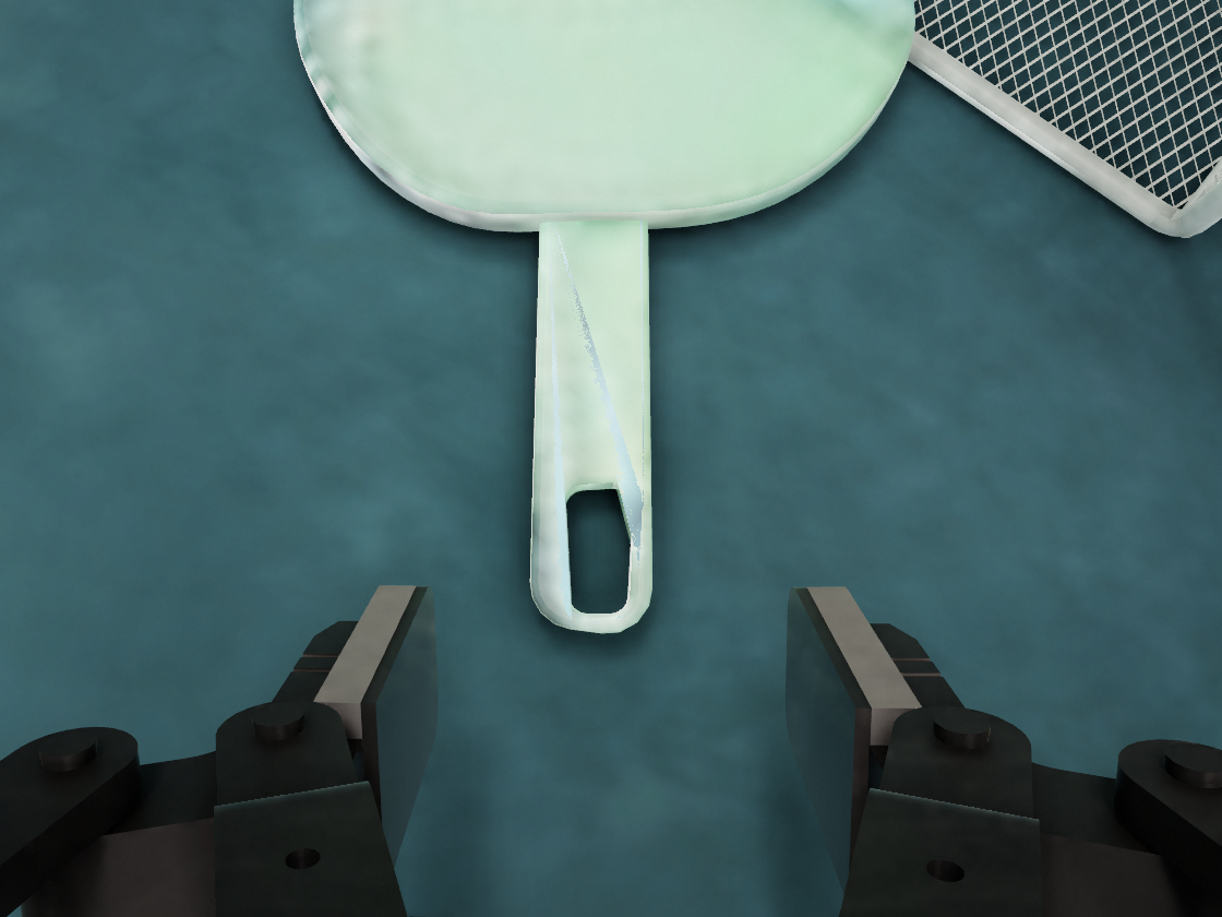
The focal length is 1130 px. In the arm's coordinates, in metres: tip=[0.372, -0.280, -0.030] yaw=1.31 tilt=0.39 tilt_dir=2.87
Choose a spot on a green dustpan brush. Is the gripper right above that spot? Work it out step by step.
Green dustpan brush: pixel (673, 81)
Going straight down, the gripper lands at: (605, 651)
Offset right in the picture ≈ 0.013 m
Offset up in the picture ≈ 0.106 m
Picture right, in the arm's axes = (cos(yaw), sin(yaw)) = (cos(1.31), sin(1.31)) = (0.258, 0.966)
Picture up, in the arm's axes = (-sin(yaw), cos(yaw)) = (-0.966, 0.258)
Move = offset right · picture right + offset up · picture up = 0.013 · (0.258, 0.966) + 0.106 · (-0.966, 0.258) = (-0.099, 0.040) m
New position = tip + move = (0.372, -0.280) + (-0.099, 0.040) = (0.273, -0.240) m
Length of the move = √((-0.099)² + 0.040²) = 0.107 m
Lined up (within 0.02 m)? 0.107 ≥ 0.02, so no
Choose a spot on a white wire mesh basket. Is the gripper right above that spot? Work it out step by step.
White wire mesh basket: pixel (998, 105)
Going straight down, the gripper lands at: (605, 651)
Offset right in the picture ≈ 0.076 m
Offset up in the picture ≈ 0.105 m
Picture right, in the arm's axes = (cos(yaw), sin(yaw)) = (cos(1.31), sin(1.31)) = (0.258, 0.966)
Picture up, in the arm's axes = (-sin(yaw), cos(yaw)) = (-0.966, 0.258)
Move = offset right · picture right + offset up · picture up = 0.076 · (0.258, 0.966) + 0.105 · (-0.966, 0.258) = (-0.082, 0.101) m
New position = tip + move = (0.372, -0.280) + (-0.082, 0.101) = (0.290, -0.179) m
Length of the move = √((-0.082)² + 0.101²) = 0.130 m
Lined up (within 0.02 m)? 0.130 ≥ 0.02, so no
